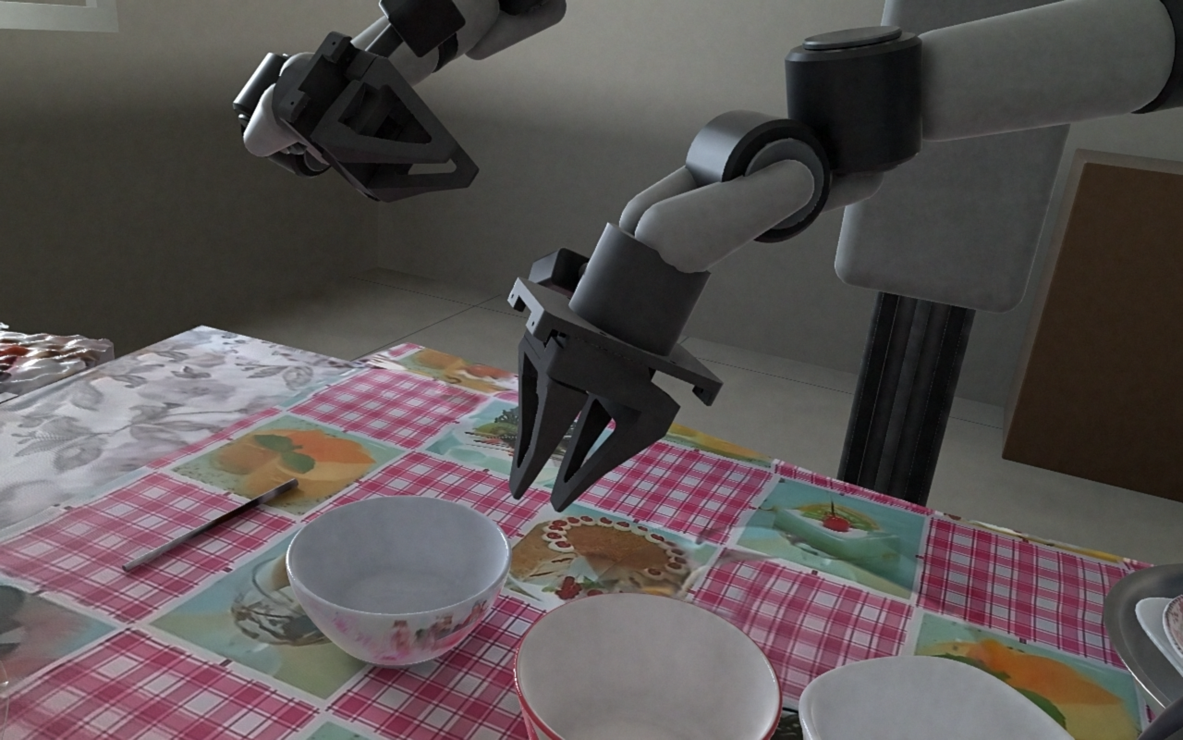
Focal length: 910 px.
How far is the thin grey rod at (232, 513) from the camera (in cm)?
59.3
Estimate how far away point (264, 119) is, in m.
0.61
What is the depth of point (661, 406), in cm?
44.1
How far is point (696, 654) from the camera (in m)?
0.43
